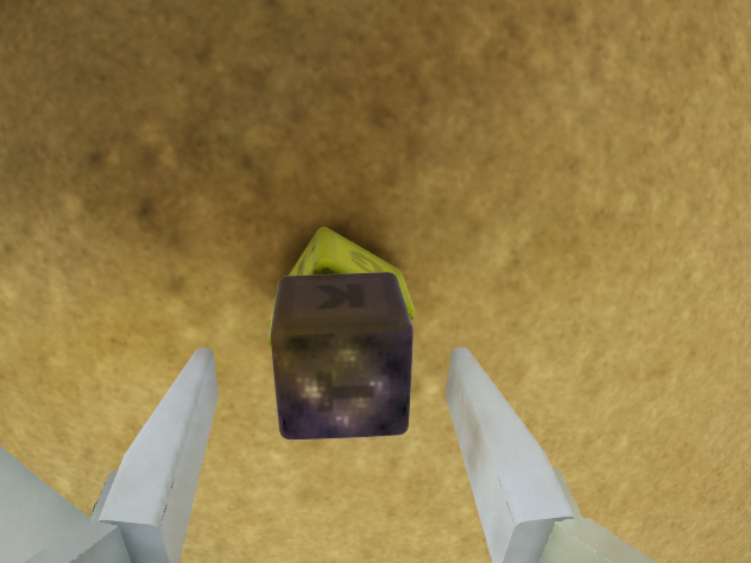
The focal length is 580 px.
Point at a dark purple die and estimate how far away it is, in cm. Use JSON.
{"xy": [333, 369], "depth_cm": 14.6}
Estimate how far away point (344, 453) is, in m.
0.250
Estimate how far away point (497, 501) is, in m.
0.108
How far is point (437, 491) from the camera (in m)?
0.260
